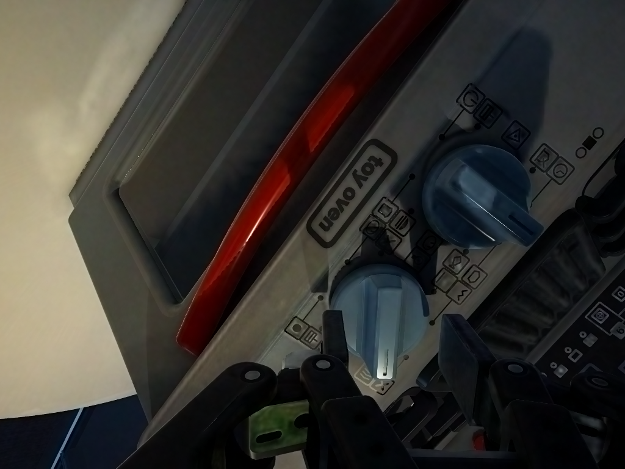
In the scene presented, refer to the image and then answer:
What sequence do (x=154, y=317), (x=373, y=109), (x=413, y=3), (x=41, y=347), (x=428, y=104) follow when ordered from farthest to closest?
(x=41, y=347) → (x=154, y=317) → (x=373, y=109) → (x=413, y=3) → (x=428, y=104)

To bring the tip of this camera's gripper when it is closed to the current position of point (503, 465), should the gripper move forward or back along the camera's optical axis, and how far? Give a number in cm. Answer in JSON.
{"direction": "back", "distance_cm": 7.9}

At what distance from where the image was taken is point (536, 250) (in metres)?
0.19

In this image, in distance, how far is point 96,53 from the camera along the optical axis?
1.267 feet

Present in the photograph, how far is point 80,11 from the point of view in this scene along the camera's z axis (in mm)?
363

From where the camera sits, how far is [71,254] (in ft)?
1.59

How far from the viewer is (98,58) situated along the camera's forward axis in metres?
0.39

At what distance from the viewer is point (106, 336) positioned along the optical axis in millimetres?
580

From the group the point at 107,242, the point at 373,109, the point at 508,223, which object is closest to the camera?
the point at 508,223

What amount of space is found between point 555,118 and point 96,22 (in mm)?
365

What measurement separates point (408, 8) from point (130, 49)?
29.0 centimetres

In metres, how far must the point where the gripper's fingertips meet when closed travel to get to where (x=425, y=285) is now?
0.03

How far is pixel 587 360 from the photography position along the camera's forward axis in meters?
0.32

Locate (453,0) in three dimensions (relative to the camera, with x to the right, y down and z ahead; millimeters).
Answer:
(67, -112, 215)

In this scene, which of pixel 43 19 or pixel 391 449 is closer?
pixel 391 449

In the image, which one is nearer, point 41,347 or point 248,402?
point 248,402

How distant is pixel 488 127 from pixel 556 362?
0.23m

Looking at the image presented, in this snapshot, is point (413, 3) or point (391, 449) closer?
point (391, 449)

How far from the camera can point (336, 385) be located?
0.355ft

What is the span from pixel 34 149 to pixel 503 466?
444mm

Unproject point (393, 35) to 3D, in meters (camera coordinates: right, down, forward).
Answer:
(0.037, -0.091, 0.206)

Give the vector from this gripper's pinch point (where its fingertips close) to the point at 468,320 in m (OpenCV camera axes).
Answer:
(0.042, 0.001, 0.034)

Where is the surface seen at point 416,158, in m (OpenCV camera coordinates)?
(0.040, -0.029, 0.174)

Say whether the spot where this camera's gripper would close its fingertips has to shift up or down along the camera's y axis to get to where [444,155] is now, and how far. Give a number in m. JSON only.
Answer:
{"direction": "up", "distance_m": 0.068}

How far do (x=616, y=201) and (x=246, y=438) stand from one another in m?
0.18

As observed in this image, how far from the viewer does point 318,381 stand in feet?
0.36

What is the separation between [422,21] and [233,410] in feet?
0.61
